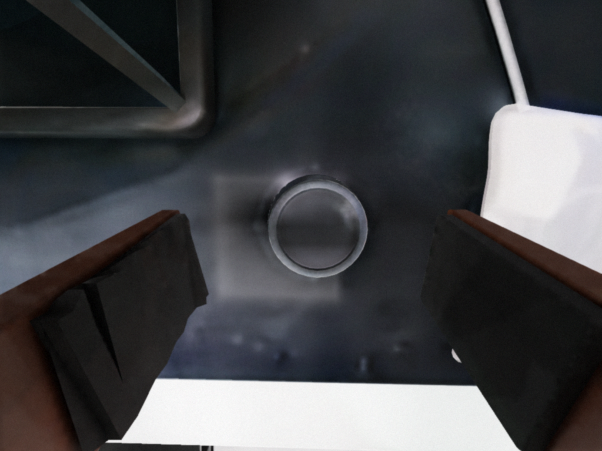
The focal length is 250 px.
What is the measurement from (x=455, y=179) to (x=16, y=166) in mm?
227

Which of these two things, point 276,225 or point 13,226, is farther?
point 13,226

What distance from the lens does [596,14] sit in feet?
0.376

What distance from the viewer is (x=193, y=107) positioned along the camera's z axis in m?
0.109

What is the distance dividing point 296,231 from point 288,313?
0.056 meters

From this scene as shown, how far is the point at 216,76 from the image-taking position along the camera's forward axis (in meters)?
0.121

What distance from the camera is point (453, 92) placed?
0.393 ft

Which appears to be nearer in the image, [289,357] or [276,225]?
[276,225]

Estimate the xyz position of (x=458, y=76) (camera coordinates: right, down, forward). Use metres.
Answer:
(0.076, -0.072, 0.119)

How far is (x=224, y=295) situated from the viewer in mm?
135

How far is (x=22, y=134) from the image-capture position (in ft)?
0.390

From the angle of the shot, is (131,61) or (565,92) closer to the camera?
(131,61)

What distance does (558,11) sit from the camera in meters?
0.115

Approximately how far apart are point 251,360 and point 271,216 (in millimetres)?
89

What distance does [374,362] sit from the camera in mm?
138

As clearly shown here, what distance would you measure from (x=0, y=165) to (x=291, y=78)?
158mm

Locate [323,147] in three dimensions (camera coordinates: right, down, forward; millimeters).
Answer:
(11, -39, 124)
